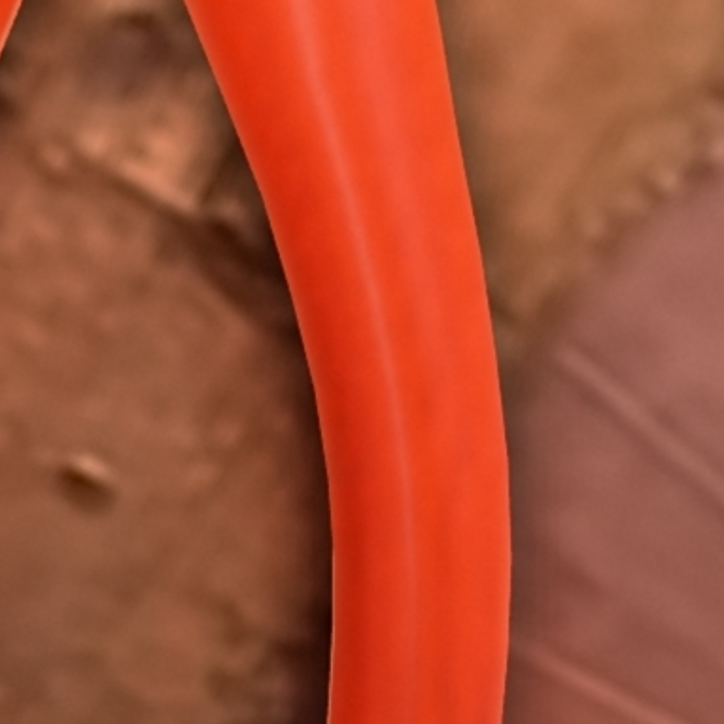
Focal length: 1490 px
What's the depth to the point at 390,8? Answer in m.
0.088 m
What's the depth to the point at 467,292? Answer in m.
0.096 m
What's the depth to the point at 379,577? Answer in m.
0.100 m
What's the depth to the point at 362,685? Answer in m.
0.103 m
What's the depth to the point at 386,613? Answer in m.
0.101 m
What's the depth to the point at 373,327? Answer in m.
0.094 m
Let me know the depth of the point at 443,104. Answer in m.
0.093 m
